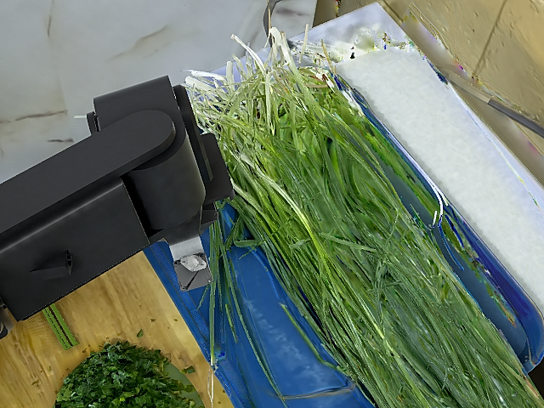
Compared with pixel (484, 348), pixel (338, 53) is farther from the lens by 22cm.
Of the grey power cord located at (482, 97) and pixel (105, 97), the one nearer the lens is pixel (105, 97).
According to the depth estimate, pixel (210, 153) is 63cm from the camera.
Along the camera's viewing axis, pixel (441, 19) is 94cm out.
